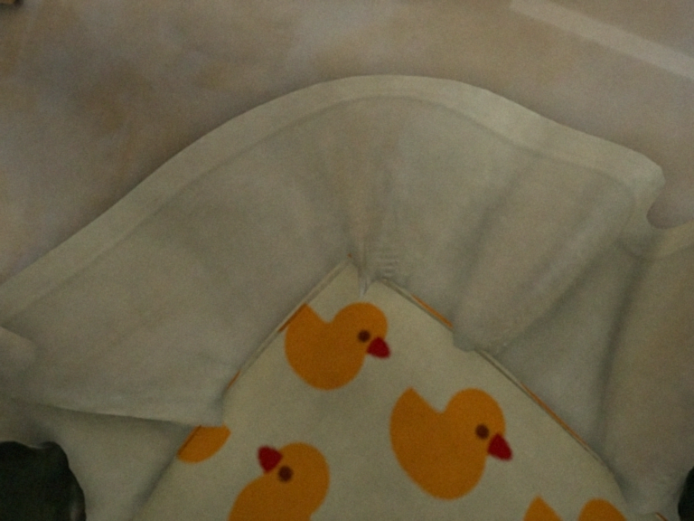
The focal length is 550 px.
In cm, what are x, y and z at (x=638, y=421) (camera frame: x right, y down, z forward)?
(3.9, 2.1, 7.3)

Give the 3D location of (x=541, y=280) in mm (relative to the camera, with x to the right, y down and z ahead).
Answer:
(26, 3, 74)

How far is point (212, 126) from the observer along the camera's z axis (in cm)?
11.4

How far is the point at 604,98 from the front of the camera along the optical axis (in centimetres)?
11.0

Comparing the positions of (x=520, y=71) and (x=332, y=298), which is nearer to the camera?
(x=332, y=298)

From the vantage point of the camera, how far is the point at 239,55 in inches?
4.55

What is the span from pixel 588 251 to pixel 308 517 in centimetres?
5.1

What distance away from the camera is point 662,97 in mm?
110

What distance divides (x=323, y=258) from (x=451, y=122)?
28mm

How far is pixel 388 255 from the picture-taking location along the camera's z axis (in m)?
0.080

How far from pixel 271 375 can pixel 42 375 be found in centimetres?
3.0

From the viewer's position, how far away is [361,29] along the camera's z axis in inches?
4.52

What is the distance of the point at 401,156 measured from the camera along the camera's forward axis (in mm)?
74

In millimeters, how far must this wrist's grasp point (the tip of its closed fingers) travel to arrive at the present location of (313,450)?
10

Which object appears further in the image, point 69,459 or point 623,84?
point 623,84

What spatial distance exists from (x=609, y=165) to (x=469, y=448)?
43 mm

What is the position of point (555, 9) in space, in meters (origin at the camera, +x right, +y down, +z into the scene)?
(0.043, -0.052, 0.113)

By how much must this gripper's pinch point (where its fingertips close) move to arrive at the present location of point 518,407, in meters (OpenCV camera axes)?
(0.020, -0.002, 0.006)

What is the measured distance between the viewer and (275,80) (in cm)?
11.4

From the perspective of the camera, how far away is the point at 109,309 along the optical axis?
79 mm

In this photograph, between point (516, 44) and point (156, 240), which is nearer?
point (156, 240)

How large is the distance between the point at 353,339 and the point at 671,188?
0.072 meters

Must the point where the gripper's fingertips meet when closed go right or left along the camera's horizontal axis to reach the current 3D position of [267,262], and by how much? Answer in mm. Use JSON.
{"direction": "left", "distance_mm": 17}

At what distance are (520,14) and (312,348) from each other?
0.082 metres
